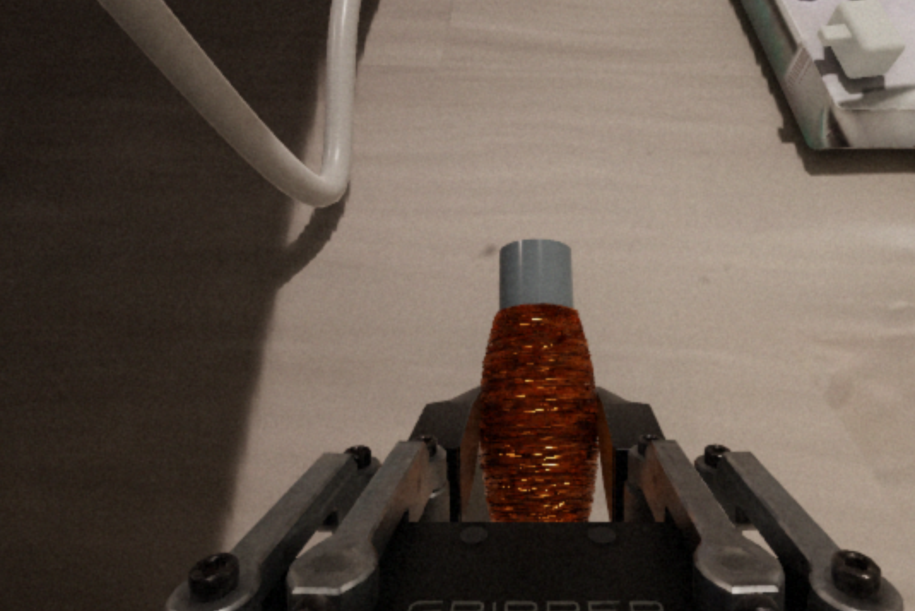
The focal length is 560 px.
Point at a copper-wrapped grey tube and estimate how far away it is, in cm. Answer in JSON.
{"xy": [532, 428], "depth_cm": 15.3}
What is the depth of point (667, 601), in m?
0.074
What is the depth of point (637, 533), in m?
0.088
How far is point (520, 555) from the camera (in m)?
0.083
